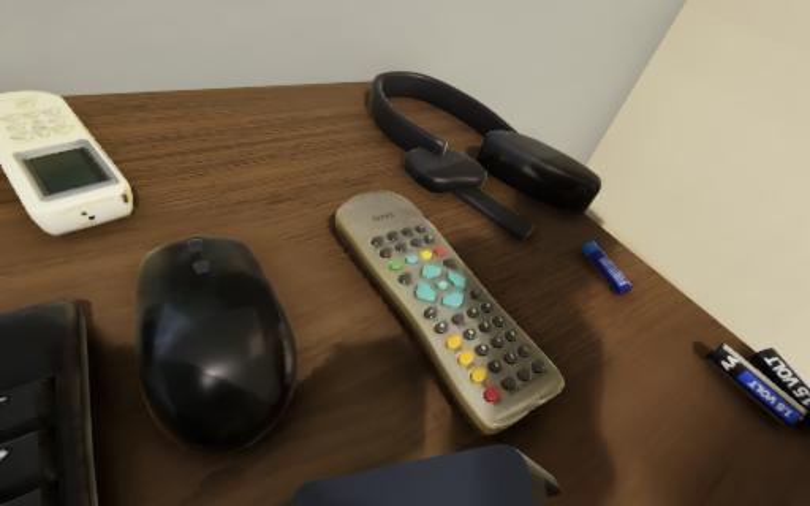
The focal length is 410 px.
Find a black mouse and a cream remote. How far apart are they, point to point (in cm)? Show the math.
Black mouse: pixel (196, 340), depth ≈ 15.4 cm
Cream remote: pixel (87, 195), depth ≈ 21.3 cm
Difference across the image ≈ 10.7 cm
Depth difference = 21.3 − 15.4 = 5.9 cm
Distance = √(difference across the image² + depth difference²) = √(10.7² + 5.9²) = 12.2 cm
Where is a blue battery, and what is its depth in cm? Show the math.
Location: (614, 280)
Edge pixels: (586, 243), (626, 292)
Apparent span = √((626 − 586)² + (292 − 243)²) = 63 px
Actual span ≈ 4.4 cm
Distance from the camera = focal length × actual span / apparent span = 410 × 4.4 / 63 = 28.6 cm
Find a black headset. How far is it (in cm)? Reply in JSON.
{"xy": [554, 171], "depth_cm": 31.9}
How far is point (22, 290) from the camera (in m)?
0.191
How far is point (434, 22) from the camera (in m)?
0.453
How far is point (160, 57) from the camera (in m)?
0.335
